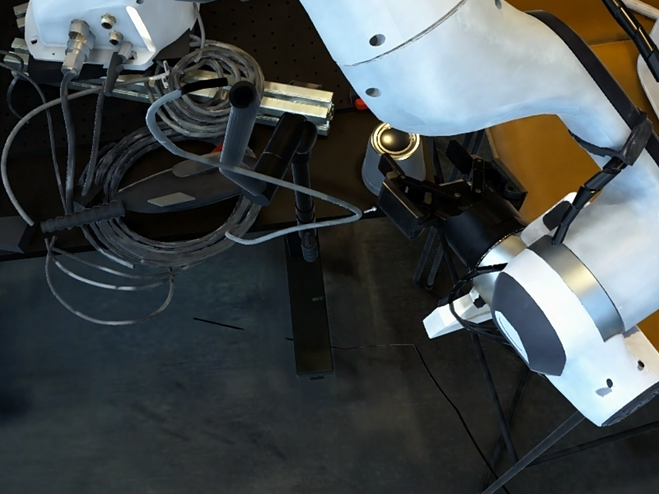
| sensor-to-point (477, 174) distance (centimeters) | 82.5 |
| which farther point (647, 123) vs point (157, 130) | point (647, 123) |
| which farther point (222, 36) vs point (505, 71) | point (222, 36) |
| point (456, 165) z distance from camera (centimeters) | 87.4 |
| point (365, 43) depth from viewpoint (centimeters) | 48.3 |
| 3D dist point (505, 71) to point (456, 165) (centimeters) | 37.4 |
